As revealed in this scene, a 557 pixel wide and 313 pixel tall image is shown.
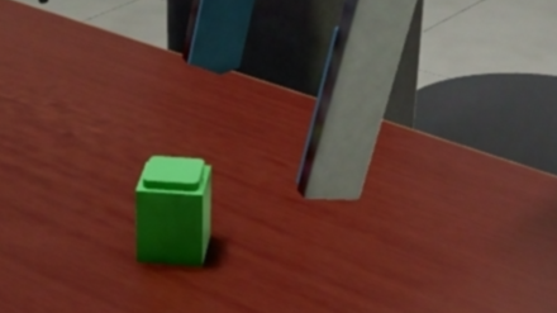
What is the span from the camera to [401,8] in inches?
16.81

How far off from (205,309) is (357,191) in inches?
8.58

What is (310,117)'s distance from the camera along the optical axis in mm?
851

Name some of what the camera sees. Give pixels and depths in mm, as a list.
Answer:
- tall green brick (175, 217): 679 mm

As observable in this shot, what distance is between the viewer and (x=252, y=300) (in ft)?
2.177

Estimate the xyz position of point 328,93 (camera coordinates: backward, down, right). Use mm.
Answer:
(-434, -19, 15)

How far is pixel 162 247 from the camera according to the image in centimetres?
68.7

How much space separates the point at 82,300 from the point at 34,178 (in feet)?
0.428

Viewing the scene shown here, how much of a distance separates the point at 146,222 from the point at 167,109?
183mm

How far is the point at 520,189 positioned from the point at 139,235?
212 millimetres

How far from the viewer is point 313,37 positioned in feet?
3.165

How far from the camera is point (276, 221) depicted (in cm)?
73.4

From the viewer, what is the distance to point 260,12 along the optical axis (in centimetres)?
98.1

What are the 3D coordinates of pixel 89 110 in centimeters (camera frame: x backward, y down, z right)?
(-85.1, -2.7, -11.1)

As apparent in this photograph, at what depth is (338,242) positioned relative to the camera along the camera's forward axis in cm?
71.6
